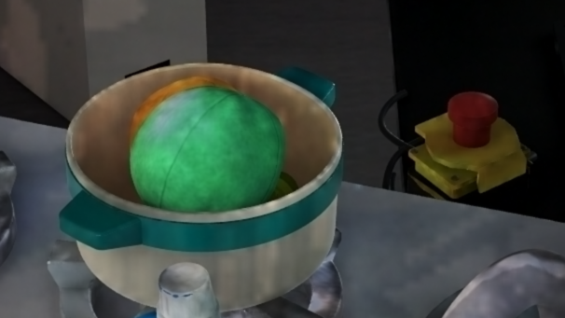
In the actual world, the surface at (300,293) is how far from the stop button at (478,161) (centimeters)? 62.1
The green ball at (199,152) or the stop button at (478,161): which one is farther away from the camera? stop button
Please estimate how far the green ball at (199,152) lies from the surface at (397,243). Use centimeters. 17.1
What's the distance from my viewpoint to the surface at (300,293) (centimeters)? 91.9
